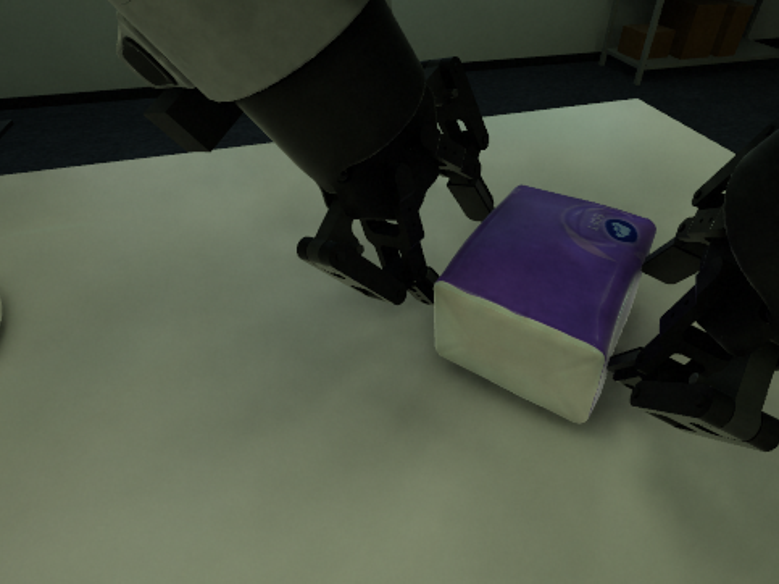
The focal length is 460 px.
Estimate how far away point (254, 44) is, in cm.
14.8
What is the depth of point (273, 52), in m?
0.151
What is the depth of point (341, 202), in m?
0.213
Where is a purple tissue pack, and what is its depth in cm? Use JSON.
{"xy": [513, 317], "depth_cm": 22.9}
